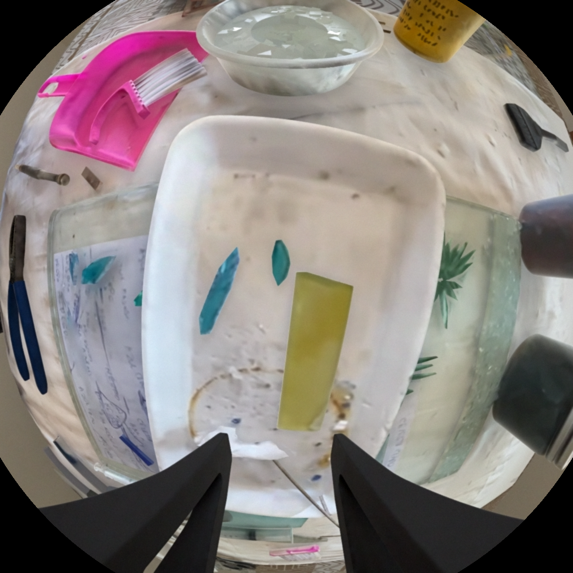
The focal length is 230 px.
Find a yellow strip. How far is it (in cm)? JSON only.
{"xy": [301, 368], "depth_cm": 11.7}
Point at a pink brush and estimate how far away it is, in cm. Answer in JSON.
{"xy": [177, 77], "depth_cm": 9.9}
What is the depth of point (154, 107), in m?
0.108
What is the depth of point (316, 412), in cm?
12.1
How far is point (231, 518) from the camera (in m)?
0.138
